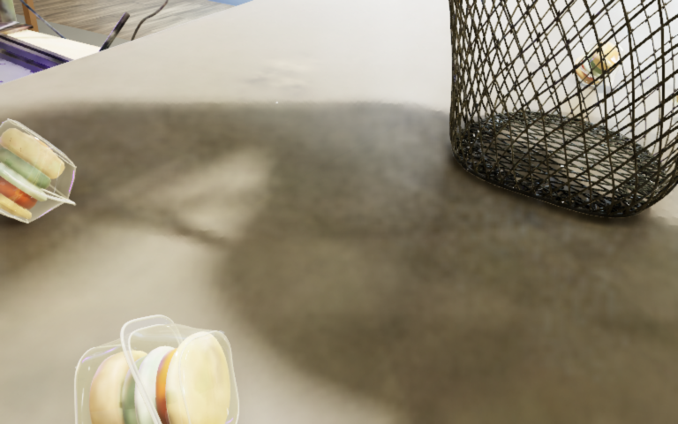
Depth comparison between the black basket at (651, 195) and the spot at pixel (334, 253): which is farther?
black basket at (651, 195)
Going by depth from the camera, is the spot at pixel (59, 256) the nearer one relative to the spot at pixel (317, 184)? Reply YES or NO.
YES
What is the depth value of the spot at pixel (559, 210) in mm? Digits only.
269
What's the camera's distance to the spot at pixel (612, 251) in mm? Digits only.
242
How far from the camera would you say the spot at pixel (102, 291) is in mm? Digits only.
186
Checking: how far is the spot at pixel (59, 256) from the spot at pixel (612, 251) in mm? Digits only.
230
